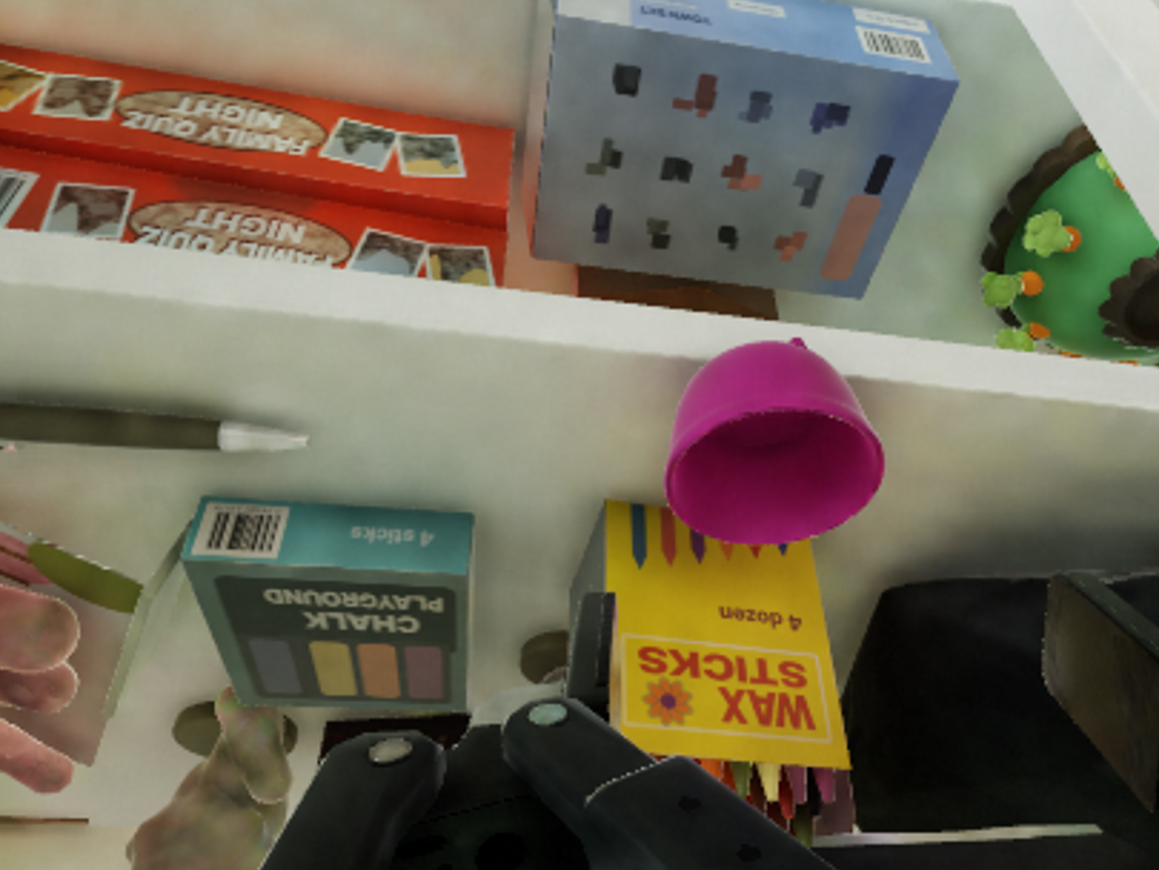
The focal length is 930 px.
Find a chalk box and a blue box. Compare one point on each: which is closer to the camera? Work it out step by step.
Chalk box: pixel (359, 611), depth: about 30.7 cm
Blue box: pixel (774, 101), depth: about 44.0 cm
Comparison: 30.7 < 44.0
Closer: chalk box
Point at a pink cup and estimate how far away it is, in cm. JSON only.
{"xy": [788, 476], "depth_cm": 27.7}
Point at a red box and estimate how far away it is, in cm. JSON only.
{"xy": [41, 107], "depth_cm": 44.0}
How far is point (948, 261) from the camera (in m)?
0.594
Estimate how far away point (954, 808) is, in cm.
31.1
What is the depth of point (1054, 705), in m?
0.269
